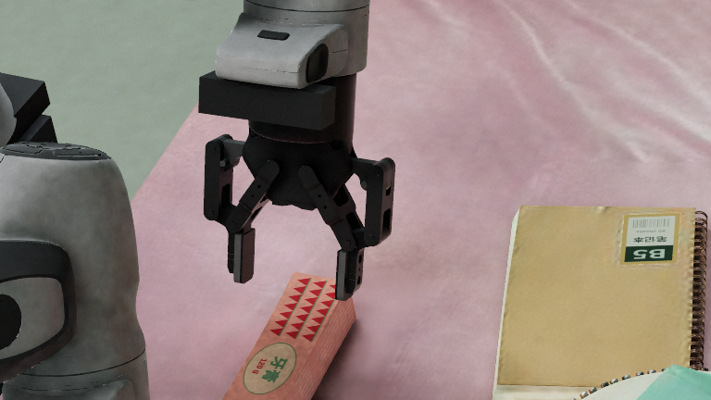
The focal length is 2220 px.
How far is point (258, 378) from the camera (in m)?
1.582
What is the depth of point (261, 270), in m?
1.730
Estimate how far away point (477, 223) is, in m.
1.743
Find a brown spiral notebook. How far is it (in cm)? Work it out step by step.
Pixel: (577, 291)
Endpoints: (502, 302), (705, 305)
Apparent size = √((705 − 502)² + (305 − 302)²) = 203 px
Real size ≈ 14.8 cm
Depth = focal length × real size ÷ apparent size = 2220 × 14.8 ÷ 203 = 161.9 cm
